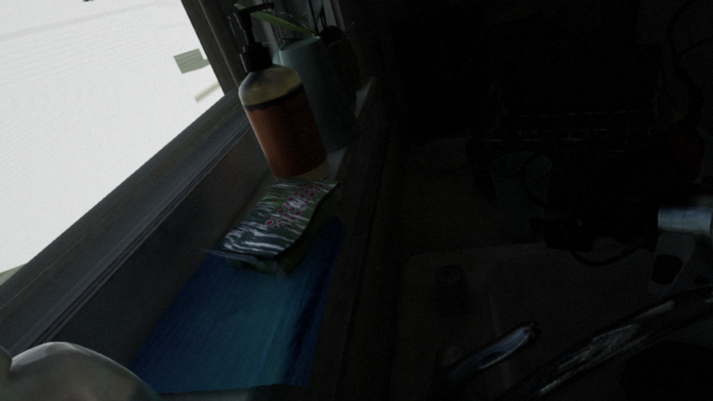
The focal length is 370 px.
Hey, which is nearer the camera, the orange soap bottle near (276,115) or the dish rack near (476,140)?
The orange soap bottle is closer.
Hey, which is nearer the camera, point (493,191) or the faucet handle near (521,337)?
The faucet handle near (521,337) is closer.
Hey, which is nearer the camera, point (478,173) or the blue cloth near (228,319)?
The blue cloth near (228,319) is closer.
